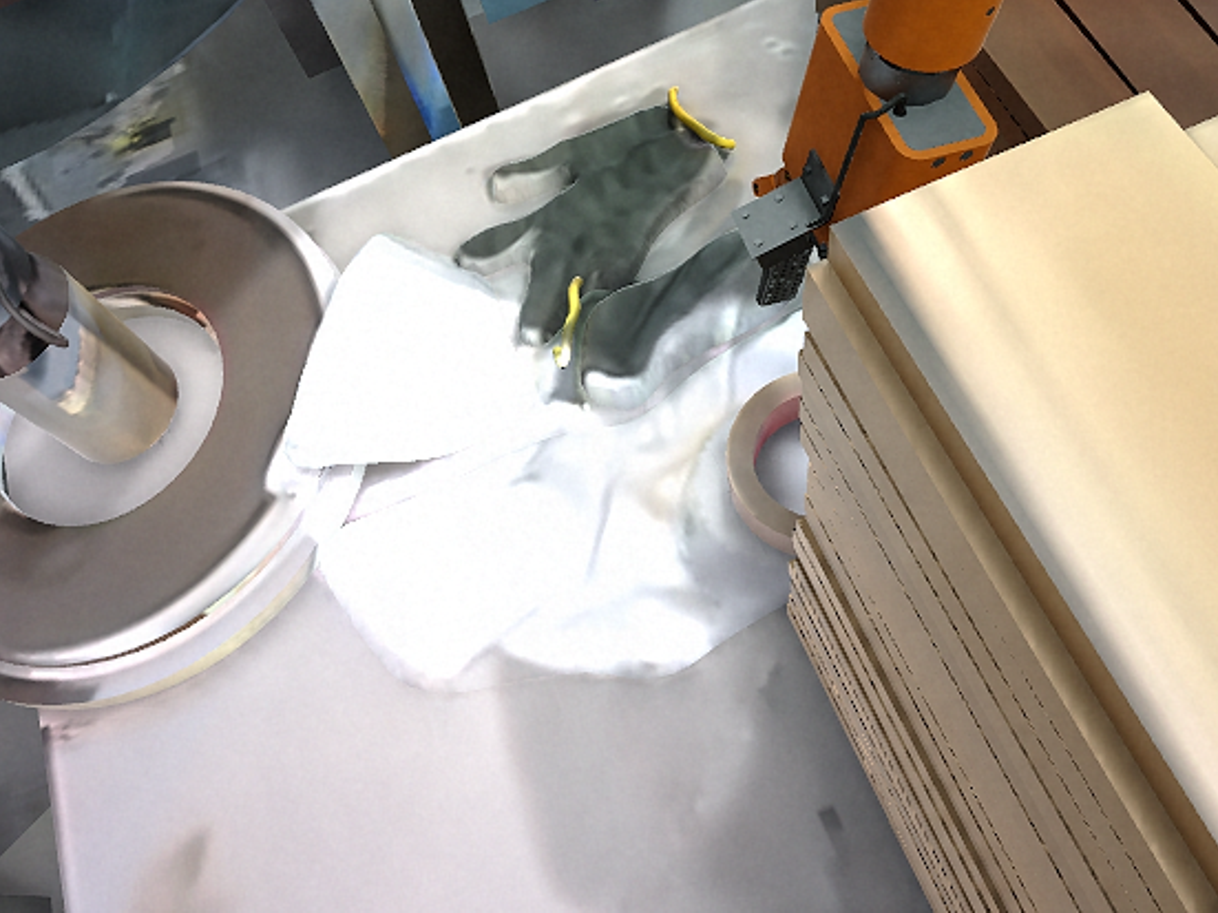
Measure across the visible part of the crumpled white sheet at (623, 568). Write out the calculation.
Physical size ≈ 17.0 cm
Endpoints: (559, 435), (674, 672)
Size in pixels = √((674 - 559)² + (672 - 435)²) = 263 px
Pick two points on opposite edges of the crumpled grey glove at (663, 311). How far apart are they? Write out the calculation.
Physical size ≈ 6.4 cm
Endpoints: (643, 281), (694, 357)
Size in pixels = √((694 - 643)² + (357 - 281)²) = 92 px
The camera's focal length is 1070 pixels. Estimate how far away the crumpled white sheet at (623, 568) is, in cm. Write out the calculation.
Depth = focal length · physical size / size in pixels = 1070 · 17.0 / 263 = 69.2 cm
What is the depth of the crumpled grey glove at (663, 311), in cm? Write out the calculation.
Depth = focal length · physical size / size in pixels = 1070 · 6.4 / 92 = 74.4 cm
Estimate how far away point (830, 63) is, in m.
0.430
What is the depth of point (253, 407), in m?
0.755
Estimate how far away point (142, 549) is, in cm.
73.1
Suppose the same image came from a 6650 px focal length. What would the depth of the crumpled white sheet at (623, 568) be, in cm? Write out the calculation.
Depth = focal length · physical size / size in pixels = 6650 · 17.0 / 263 = 429.8 cm
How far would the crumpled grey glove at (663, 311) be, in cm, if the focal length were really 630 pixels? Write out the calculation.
Depth = focal length · physical size / size in pixels = 630 · 6.4 / 92 = 43.8 cm
